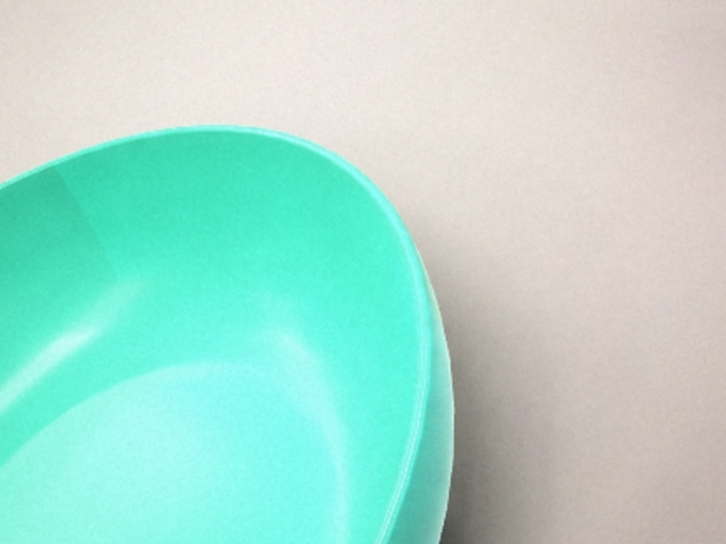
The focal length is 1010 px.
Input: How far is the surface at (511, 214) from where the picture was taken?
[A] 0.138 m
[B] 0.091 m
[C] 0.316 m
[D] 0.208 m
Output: [D]
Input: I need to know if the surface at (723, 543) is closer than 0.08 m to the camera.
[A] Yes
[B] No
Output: [B]
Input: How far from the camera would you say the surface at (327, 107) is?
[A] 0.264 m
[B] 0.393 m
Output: [A]
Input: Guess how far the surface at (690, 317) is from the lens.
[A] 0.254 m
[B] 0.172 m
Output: [B]
